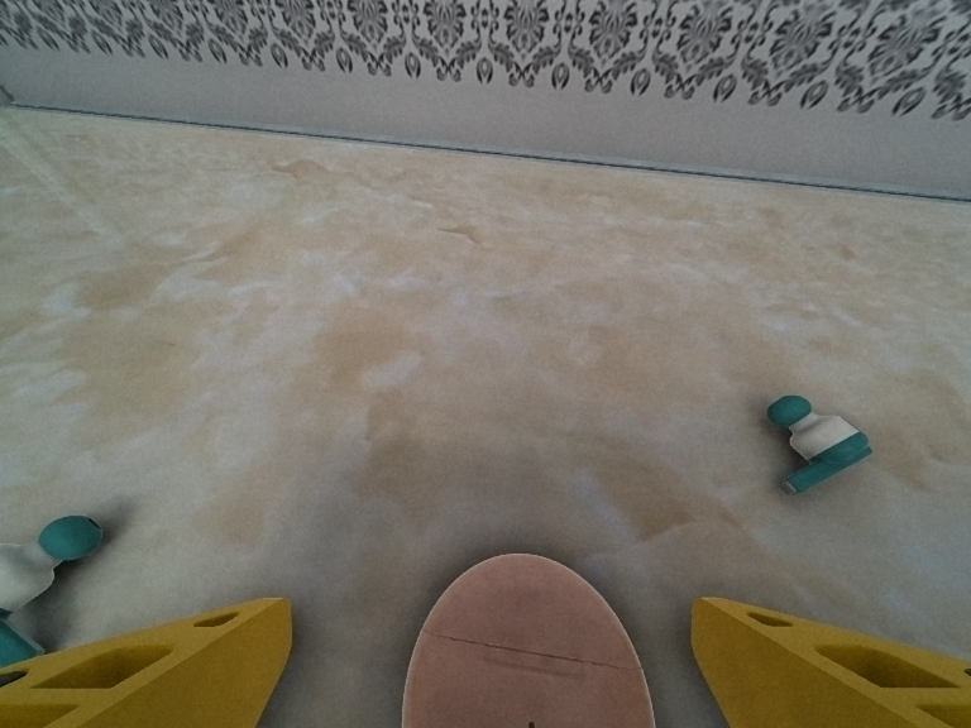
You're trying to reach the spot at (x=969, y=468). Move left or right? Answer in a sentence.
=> Aligning the TCP with the spot at (x=969, y=468) requires a shift to the right.
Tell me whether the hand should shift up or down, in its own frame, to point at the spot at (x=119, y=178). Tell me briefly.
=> It's up in the gripper's frame.
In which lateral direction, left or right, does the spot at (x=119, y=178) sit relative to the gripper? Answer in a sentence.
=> Relative to my fingers, the spot at (x=119, y=178) is on my left.
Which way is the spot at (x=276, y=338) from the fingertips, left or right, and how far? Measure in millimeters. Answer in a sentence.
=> The lateral offset of the spot at (x=276, y=338) from the gripper fingertips is 95 millimeters to the left.
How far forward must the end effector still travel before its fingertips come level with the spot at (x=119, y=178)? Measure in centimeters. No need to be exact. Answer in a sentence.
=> Along the tool axis, the spot at (x=119, y=178) sits beyond the tool tip by 16 centimeters.
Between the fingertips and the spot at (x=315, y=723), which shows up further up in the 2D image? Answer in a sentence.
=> In the 2D image, the fingertips appear further up.
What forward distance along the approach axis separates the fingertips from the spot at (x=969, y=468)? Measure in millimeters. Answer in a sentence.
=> In the pointing direction, the distance still to close between the jaws and the spot at (x=969, y=468) is 37 millimeters.
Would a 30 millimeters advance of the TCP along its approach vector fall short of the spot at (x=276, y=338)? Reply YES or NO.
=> YES
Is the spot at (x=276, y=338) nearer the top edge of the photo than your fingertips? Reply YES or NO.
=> YES.
